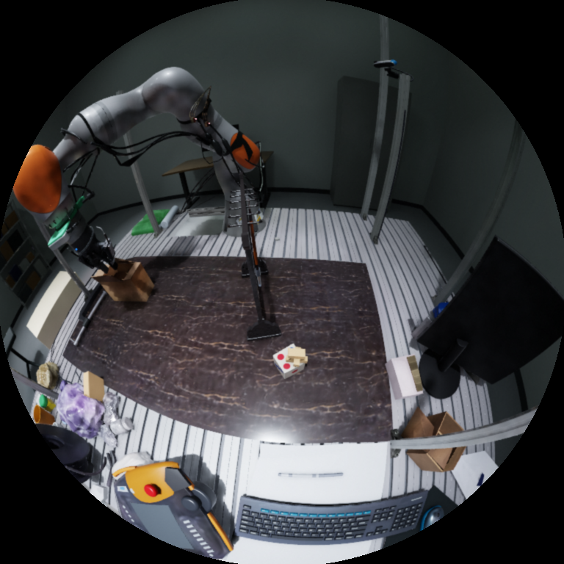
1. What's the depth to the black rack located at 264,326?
~46.2 cm.
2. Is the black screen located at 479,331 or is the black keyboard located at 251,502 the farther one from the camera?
The black screen.
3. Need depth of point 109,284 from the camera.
~52.5 cm.
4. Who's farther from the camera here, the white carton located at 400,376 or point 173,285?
Point 173,285.
